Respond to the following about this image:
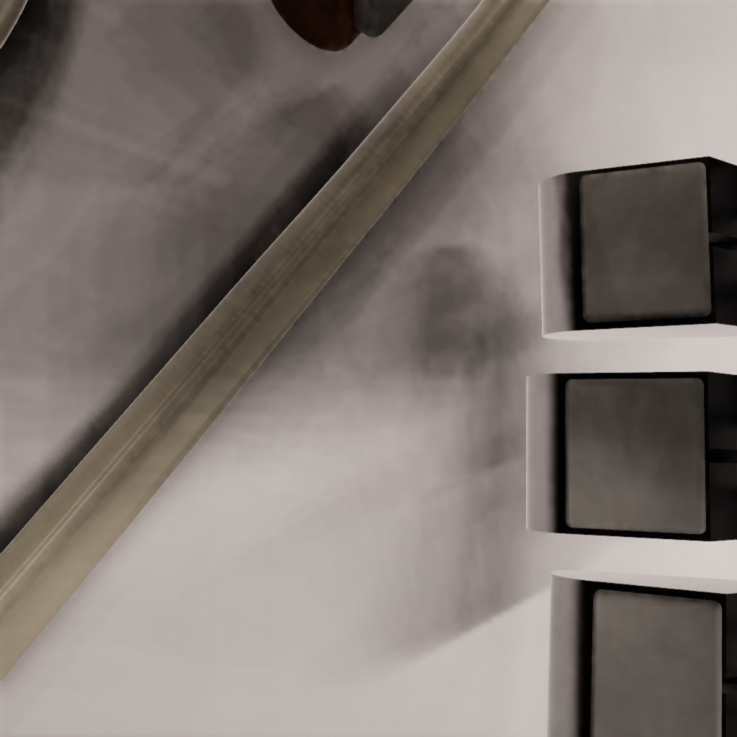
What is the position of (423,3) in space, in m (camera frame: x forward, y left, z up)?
(0.165, -0.011, 0.071)

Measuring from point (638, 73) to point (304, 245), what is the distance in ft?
0.397

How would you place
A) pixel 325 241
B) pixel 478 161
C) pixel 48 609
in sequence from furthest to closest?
pixel 478 161
pixel 325 241
pixel 48 609

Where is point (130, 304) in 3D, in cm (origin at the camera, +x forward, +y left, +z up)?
(13.1, 3.7, 1.0)

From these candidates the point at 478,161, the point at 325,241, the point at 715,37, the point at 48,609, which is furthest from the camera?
the point at 715,37

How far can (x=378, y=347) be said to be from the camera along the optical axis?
0.532 feet

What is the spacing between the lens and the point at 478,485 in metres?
0.181

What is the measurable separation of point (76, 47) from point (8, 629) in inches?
3.27

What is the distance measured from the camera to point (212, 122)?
0.138 metres

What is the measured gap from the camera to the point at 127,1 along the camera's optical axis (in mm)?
129

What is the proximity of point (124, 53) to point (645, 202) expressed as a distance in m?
0.088

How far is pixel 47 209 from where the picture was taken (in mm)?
123

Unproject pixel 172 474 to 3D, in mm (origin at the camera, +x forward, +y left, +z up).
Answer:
(137, 32, -17)

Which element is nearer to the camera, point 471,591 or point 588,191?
point 588,191

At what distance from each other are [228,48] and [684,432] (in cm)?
9.9

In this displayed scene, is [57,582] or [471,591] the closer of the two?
[57,582]

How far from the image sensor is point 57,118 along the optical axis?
123mm

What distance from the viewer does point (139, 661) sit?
135 millimetres

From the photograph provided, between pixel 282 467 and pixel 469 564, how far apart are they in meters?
0.054

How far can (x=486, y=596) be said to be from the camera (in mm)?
184

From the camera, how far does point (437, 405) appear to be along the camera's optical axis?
17.2 centimetres

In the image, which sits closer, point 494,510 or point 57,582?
point 57,582

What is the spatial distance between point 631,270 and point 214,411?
0.243 feet
